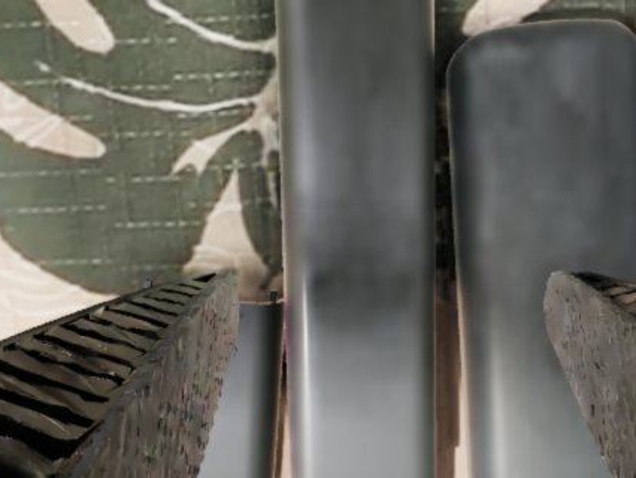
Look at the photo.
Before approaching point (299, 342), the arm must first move two centimetres left and three centimetres down.
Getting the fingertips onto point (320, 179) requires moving one centimetre left, one centimetre up and three centimetres forward.
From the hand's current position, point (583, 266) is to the right.
